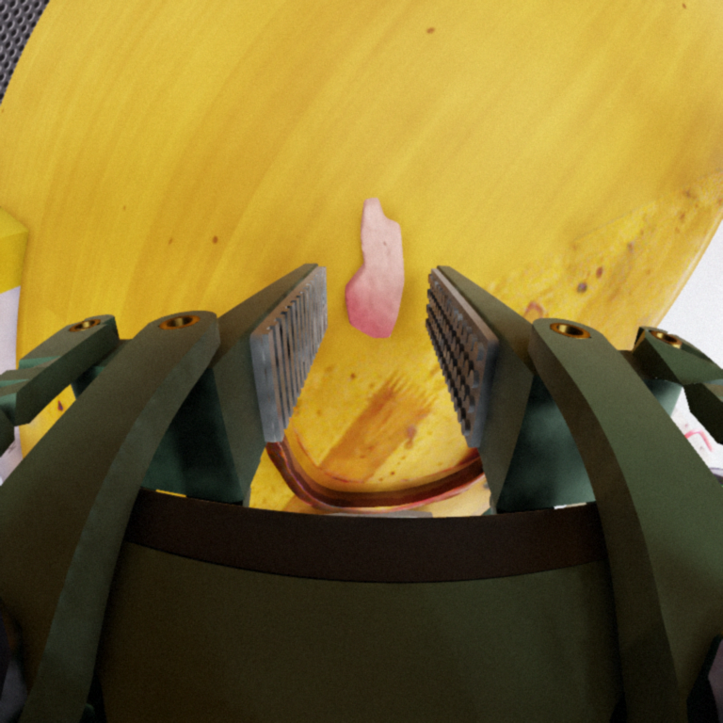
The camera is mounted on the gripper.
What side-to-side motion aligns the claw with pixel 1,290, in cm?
23.0 centimeters to the left

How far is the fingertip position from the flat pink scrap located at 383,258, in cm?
3.0 centimeters

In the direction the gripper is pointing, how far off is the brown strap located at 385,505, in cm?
2.2 centimeters

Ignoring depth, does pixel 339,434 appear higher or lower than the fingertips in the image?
lower

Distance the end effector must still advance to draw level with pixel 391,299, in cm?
2.7 centimeters

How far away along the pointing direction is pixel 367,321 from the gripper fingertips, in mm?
29 millimeters

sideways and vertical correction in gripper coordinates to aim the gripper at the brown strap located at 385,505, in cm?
0.7 centimeters to the right; 12.3 centimeters down

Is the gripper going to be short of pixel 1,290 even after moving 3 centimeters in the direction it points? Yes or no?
no

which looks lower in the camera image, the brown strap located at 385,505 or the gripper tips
the brown strap located at 385,505

